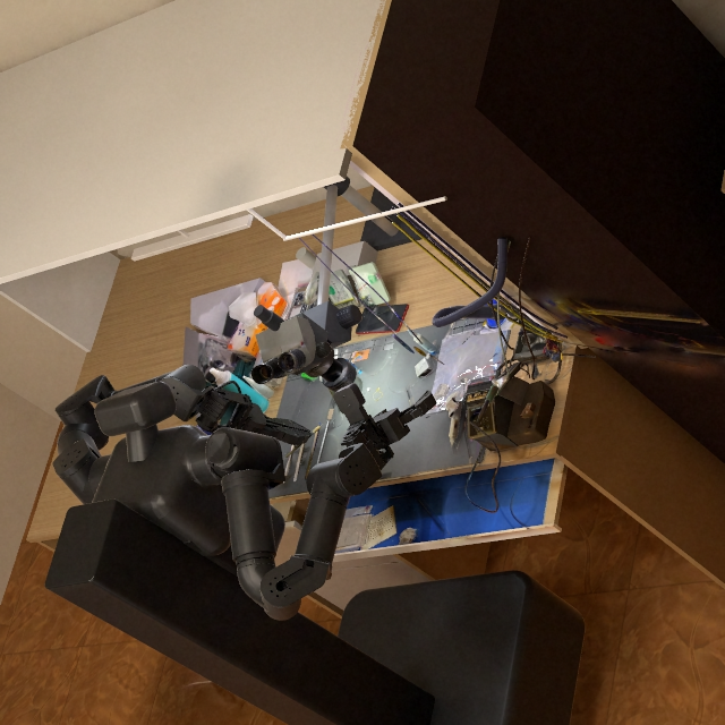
Q: What's the depth to the surface at (x=176, y=658)? (in cm) Use a full sentence.
A: The distance from the camera to the surface at (x=176, y=658) is 405 centimeters.
Q: What's the depth to the surface at (x=265, y=698)? (in cm) Use a full sentence.
A: The distance from the camera to the surface at (x=265, y=698) is 416 centimeters.
Q: What's the depth to the surface at (x=496, y=75)? (in cm) Use a full sentence.
A: The distance from the camera to the surface at (x=496, y=75) is 357 centimeters.
Q: What's the depth to the grey stereo microscope at pixel (x=315, y=344)? (in cm) Use a full sentence.
A: The distance from the camera to the grey stereo microscope at pixel (x=315, y=344) is 422 centimeters.
